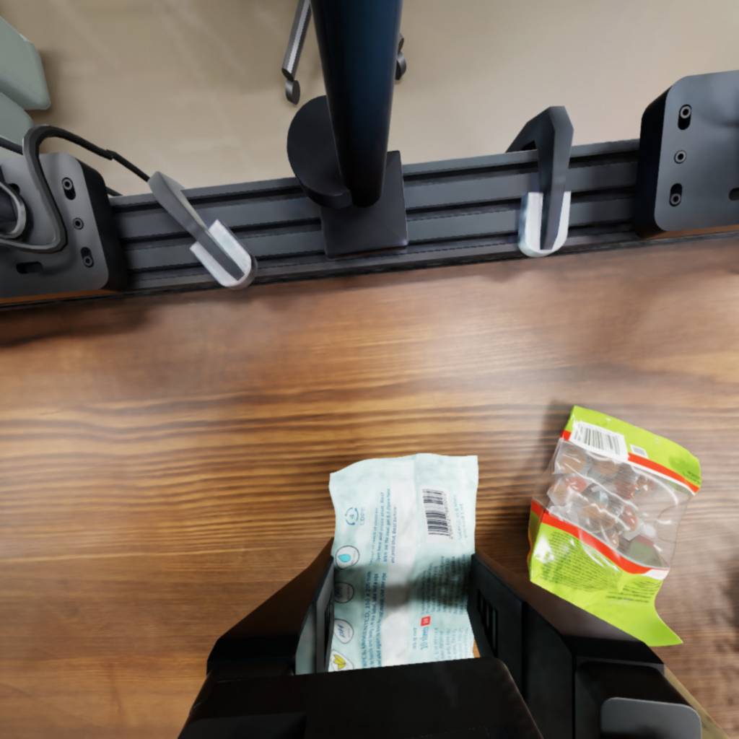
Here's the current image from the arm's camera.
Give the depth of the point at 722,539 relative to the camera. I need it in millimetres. 199
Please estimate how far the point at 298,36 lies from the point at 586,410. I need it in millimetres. 1223
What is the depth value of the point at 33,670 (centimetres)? 23.4
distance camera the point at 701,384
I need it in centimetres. 17.7
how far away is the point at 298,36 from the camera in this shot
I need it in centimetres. 67.1
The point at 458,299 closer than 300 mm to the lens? yes
